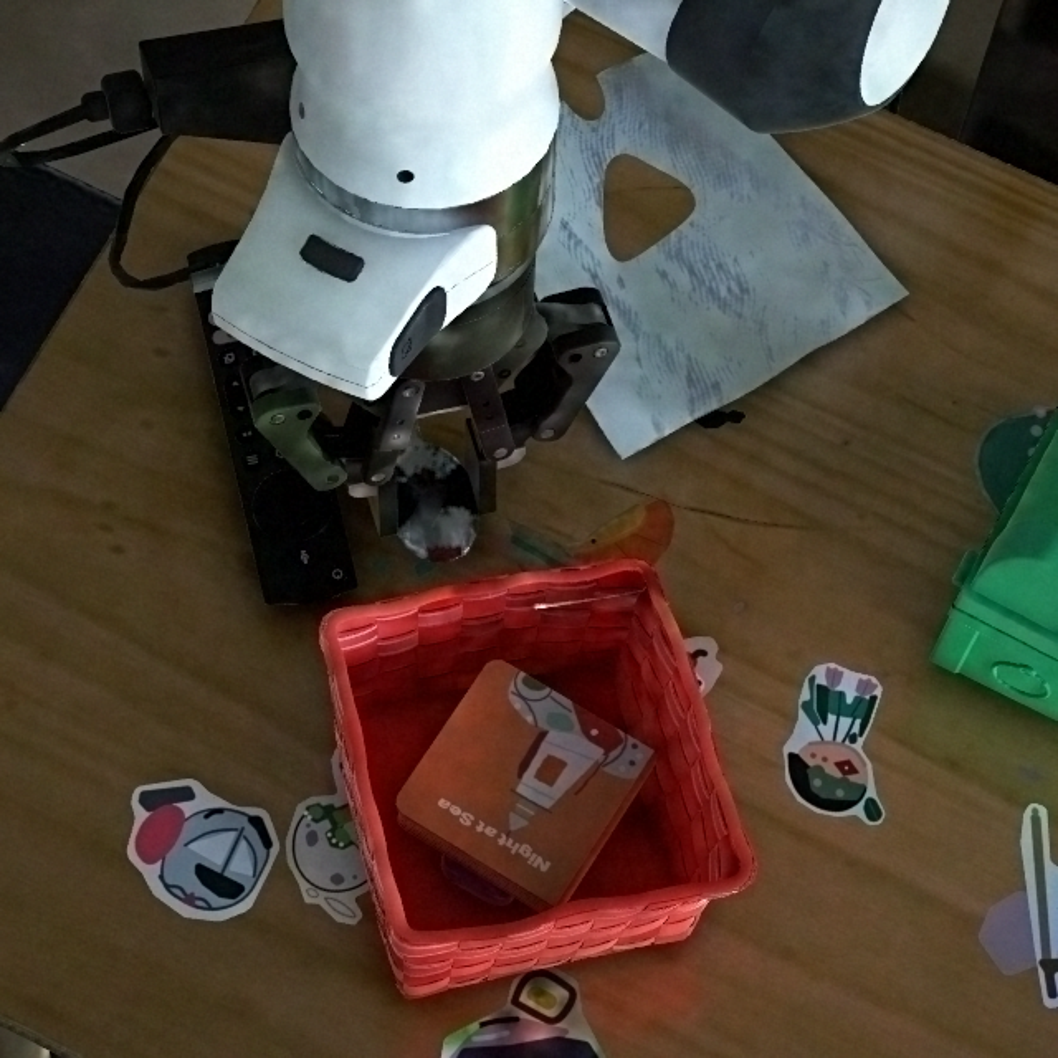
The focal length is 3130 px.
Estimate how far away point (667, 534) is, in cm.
122.9
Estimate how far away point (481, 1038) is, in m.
1.14
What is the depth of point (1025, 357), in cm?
127.0
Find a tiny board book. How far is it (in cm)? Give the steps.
Position in the image: (534, 807)
Edge pixels: (438, 734), (608, 838)
Apparent size = √((608 - 438)² + (838 - 734)²) = 199 px
Actual size ≈ 7.3 cm
Distance = focal length × actual size / apparent size = 3130 × 7.3 / 199 = 114.8 cm
